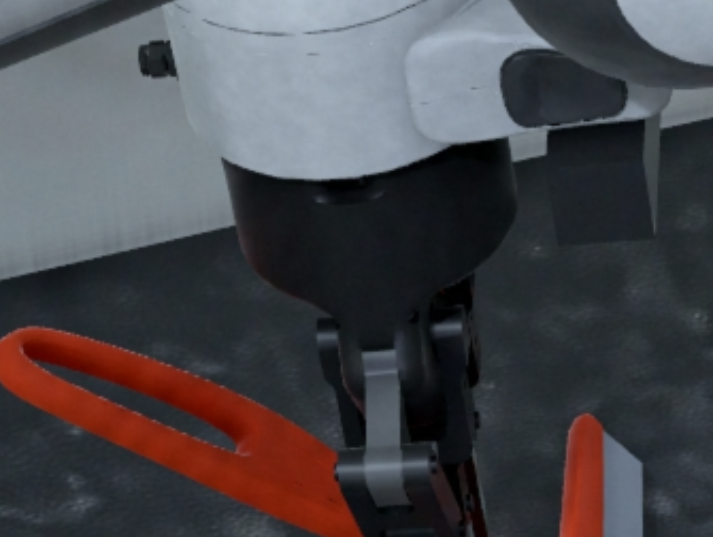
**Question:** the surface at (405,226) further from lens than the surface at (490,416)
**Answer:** No.

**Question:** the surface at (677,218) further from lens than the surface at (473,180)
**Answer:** Yes.

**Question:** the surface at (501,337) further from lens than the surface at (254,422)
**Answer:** Yes.

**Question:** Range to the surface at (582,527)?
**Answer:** Approximately 1.56 meters.

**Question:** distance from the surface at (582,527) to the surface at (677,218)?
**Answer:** Approximately 0.20 meters.

